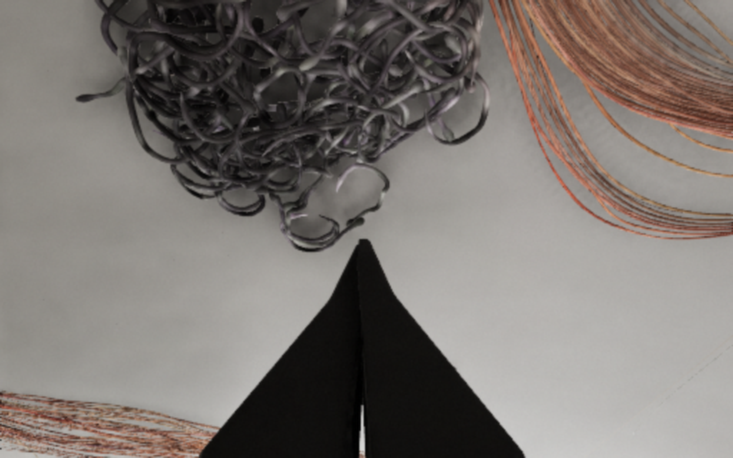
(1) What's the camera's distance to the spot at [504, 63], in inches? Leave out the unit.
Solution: 3.8
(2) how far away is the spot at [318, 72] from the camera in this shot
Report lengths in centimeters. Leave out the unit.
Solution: 8.8
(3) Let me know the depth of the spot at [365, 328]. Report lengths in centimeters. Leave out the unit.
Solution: 6.8
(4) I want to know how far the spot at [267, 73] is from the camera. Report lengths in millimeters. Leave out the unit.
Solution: 96
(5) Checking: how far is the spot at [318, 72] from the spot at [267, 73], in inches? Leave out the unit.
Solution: 0.7
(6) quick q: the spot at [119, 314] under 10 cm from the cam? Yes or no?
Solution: No.
